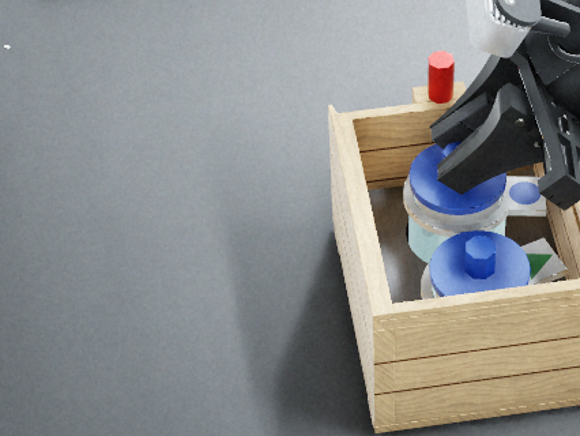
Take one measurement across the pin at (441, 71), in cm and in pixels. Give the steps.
Actual size ≈ 3.1 cm
Opposite edges: (441, 50), (441, 103)
Size in pixels = 103 − 50 = 53 px
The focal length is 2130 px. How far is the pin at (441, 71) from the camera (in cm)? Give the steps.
Distance = focal length × actual size / size in pixels = 2130 × 3.1 / 53 = 124.6 cm
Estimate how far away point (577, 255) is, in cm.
114.5
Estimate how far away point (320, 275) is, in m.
1.24
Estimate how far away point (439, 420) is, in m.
1.15
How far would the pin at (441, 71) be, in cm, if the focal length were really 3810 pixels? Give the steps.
Distance = focal length × actual size / size in pixels = 3810 × 3.1 / 53 = 222.8 cm
